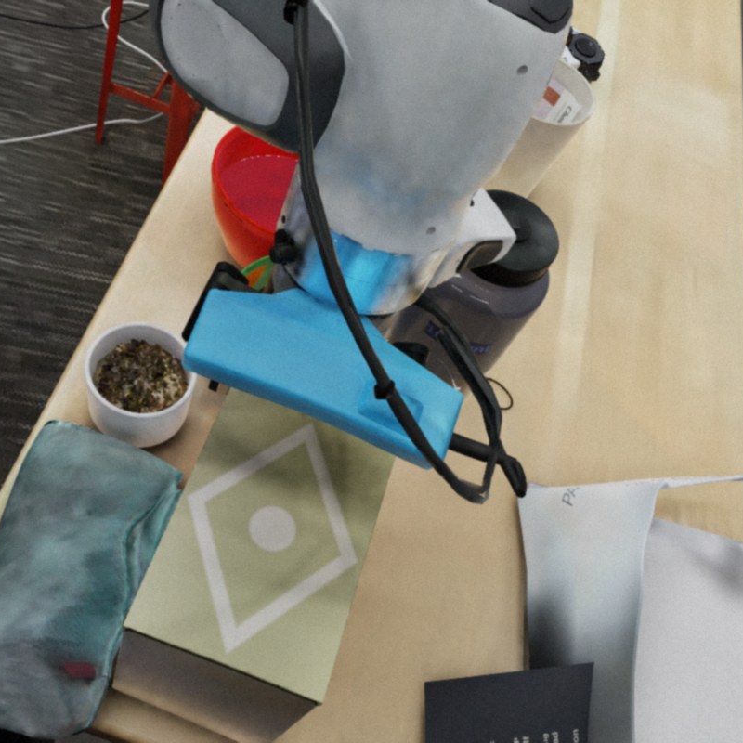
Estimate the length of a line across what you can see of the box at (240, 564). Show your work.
Actual span ≈ 10.7 cm
Opposite edges: (164, 532), (350, 611)
Span in pixels = √((350 - 164)² + (611 - 532)²) = 202 px
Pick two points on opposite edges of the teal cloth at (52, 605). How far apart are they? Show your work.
Actual span ≈ 20.1 cm
Opposite edges: (6, 729), (116, 438)
Span in pixels = √((116 - 6)² + (729 - 438)²) = 311 px
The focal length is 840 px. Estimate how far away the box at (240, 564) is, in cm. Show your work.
Depth = focal length × actual span / span in pixels = 840 × 10.7 / 202 = 44.5 cm
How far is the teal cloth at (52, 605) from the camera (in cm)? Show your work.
Depth = focal length × actual span / span in pixels = 840 × 20.1 / 311 = 54.3 cm
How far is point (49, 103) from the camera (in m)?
2.12
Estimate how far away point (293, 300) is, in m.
0.42
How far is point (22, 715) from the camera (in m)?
0.51
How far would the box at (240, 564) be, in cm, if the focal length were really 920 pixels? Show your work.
Depth = focal length × actual span / span in pixels = 920 × 10.7 / 202 = 48.7 cm
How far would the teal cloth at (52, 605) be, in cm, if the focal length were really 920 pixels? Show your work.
Depth = focal length × actual span / span in pixels = 920 × 20.1 / 311 = 59.5 cm
